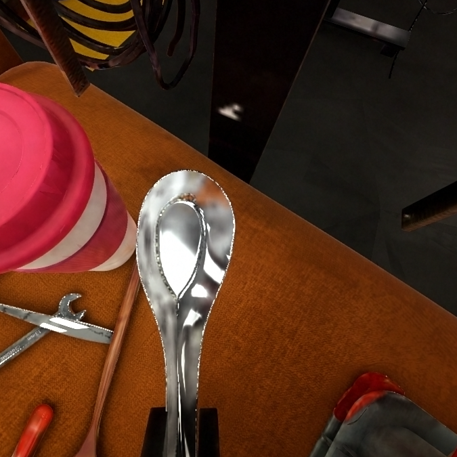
Input: Where do I need to move, side to side and up and down, to be pointing at the brown wooden spoon at <85, 455>? Measure in meters. No need to be exact. Reply in plain English.
Output: About 0.09 metres to the left and 0.13 metres down.
Input: Tell me how much farther the gripper must advance to line up with the brown wooden spoon at <85, 455>. Measure in meters. No need to be exact. Reply in plain English.
Output: Roughly 0.10 metres ahead of the tips.
Input: the red handled utensil relative to the jaws, all three axes please
Measure in meters. No need to be exact. Reply in plain English.
Output: 0.14 metres to the left, 0.13 metres down and 0.10 metres forward to reach the red handled utensil.
Input: Does aligning the hand with the silver wrench at <13, 349> involve moving right?
Output: Nope.
Input: How far past the fingertips, in the pointing direction, is the silver wrench at <13, 349>? Measure in meters. No need to be exact. Reply in plain English.
Output: 0.14 metres in the pointing direction.
Input: Is the gripper going to be short of the coiled dark cable at <195, 18> even after moving 0.16 metres in the direction it points?
Output: Nope.
